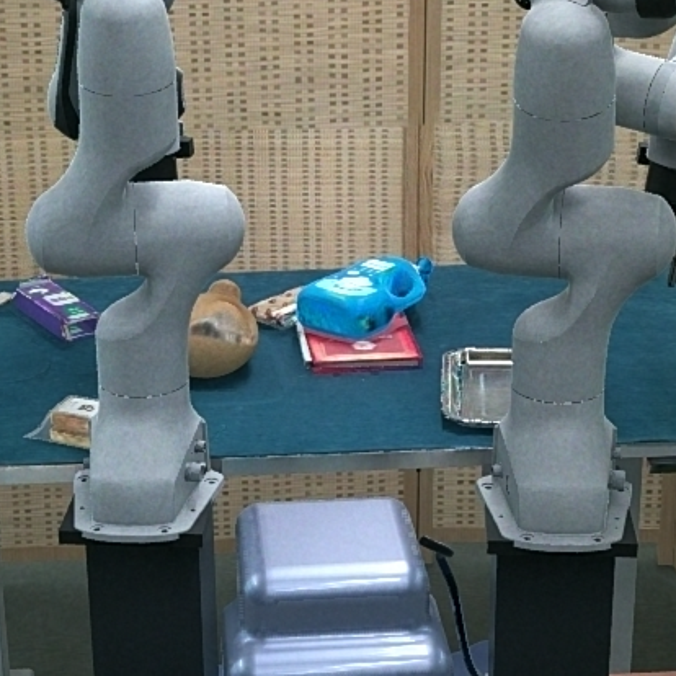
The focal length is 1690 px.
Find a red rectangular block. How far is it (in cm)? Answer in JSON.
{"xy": [405, 353], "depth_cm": 247.0}
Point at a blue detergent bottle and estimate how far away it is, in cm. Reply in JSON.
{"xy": [350, 299], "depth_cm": 250.2}
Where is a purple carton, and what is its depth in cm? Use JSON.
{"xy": [41, 291], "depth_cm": 271.1}
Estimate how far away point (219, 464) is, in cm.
214.5
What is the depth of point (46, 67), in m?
3.03
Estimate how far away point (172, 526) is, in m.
1.99
